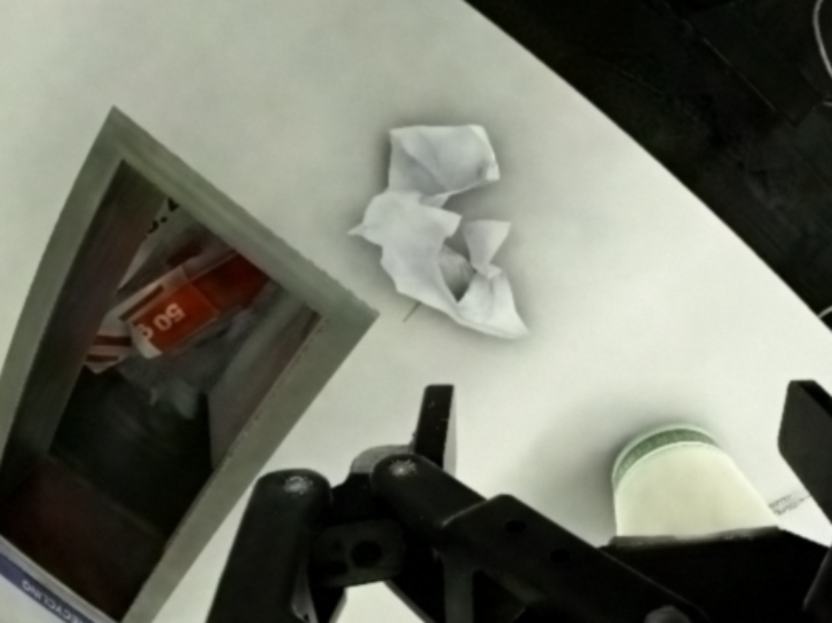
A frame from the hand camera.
(1) What's the left-right and up-down distance between where the gripper is pointing and the spot at (534, 503)?
1: left by 1.3 cm and up by 12.7 cm 2: left by 1.3 cm and down by 12.7 cm
Solution: 2
(2) How far from the camera would you say the spot at (534, 503) is?
1: 62.5 cm 2: 33.2 cm
Solution: 2
